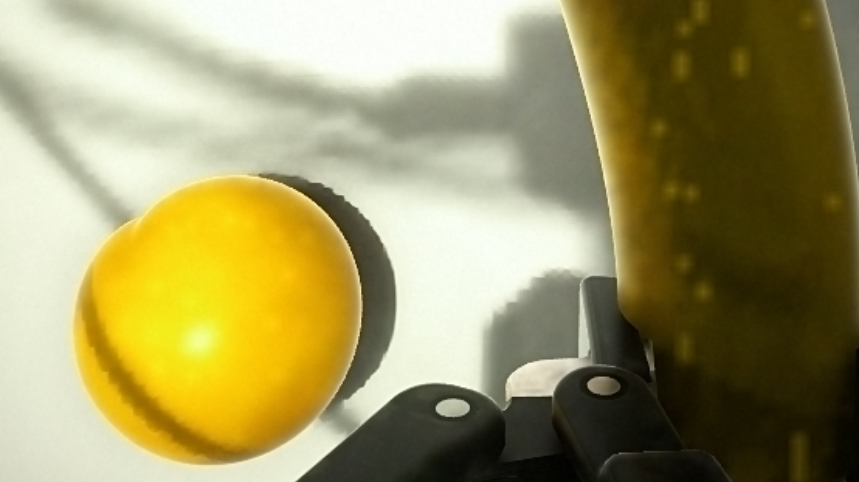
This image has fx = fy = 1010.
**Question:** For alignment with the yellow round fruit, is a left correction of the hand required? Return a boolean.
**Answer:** true

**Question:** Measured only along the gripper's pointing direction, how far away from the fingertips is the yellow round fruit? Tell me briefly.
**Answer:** Around 1.5 cm forward.

